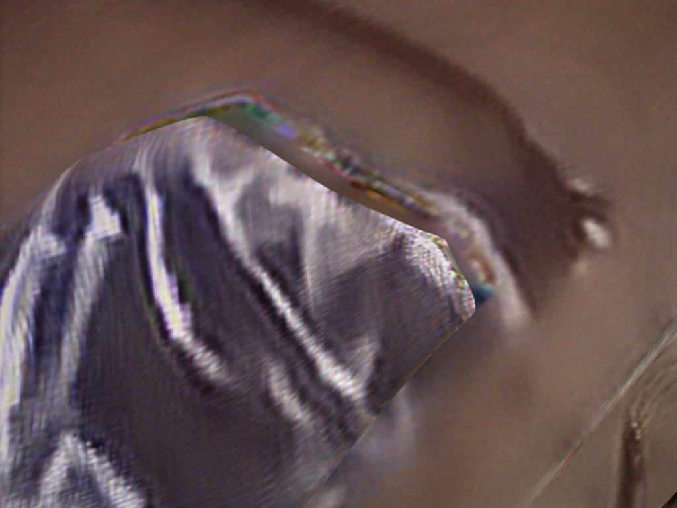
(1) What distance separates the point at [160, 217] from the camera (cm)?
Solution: 45.0
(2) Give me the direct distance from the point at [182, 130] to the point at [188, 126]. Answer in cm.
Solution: 0.4
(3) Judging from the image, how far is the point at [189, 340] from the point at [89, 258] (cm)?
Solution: 4.4
